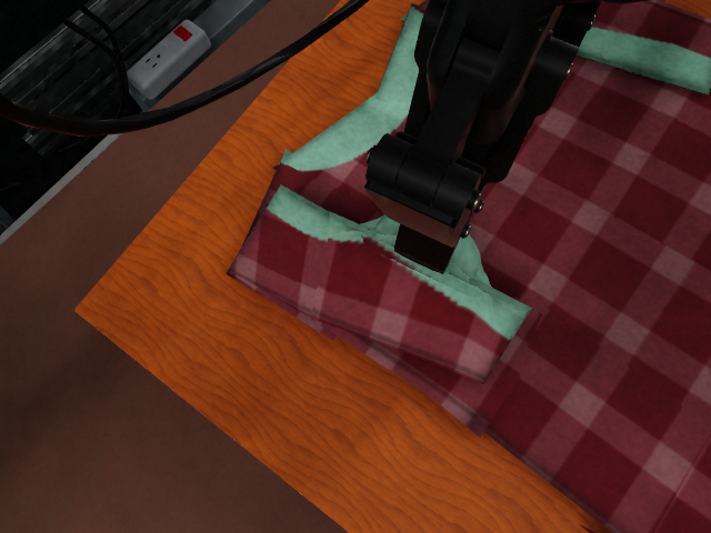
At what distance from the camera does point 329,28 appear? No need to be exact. Approx. 0.22 m.
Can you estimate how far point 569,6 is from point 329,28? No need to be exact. Approx. 0.09 m.
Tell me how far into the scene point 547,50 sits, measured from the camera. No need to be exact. Approx. 0.14 m.
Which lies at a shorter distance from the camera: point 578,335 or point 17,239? Point 578,335.
